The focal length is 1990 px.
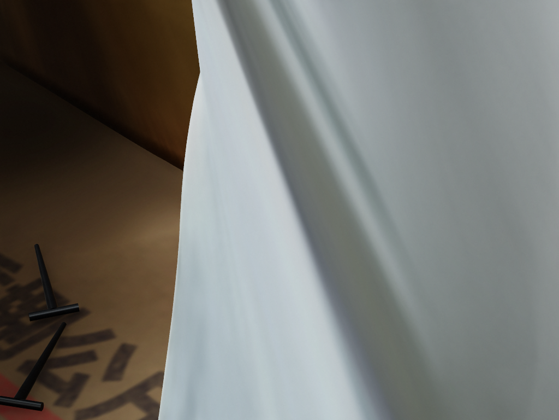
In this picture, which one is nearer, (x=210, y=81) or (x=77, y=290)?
(x=210, y=81)

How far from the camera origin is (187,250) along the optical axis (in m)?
0.701

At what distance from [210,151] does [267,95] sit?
87mm

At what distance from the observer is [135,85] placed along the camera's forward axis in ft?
4.007

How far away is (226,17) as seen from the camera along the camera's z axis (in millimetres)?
595

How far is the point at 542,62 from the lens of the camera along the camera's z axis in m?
0.412

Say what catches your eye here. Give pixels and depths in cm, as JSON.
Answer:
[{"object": "black pin", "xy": [21, 403], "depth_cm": 104.9}]

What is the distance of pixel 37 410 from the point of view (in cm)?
104.8

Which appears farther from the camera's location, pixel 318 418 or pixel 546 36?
pixel 318 418

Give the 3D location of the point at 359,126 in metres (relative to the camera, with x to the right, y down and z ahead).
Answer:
(0.020, -0.021, 0.505)

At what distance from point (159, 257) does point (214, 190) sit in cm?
49.5

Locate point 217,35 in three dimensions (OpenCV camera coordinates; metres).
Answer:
(-0.019, -0.053, 0.609)

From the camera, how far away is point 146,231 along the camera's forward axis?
3.871 ft

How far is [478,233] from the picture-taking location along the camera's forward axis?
458 mm

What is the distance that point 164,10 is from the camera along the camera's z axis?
1.145 metres

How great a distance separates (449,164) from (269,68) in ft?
0.410

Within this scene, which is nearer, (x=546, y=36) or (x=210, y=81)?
(x=546, y=36)

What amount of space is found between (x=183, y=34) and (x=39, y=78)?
0.214 m
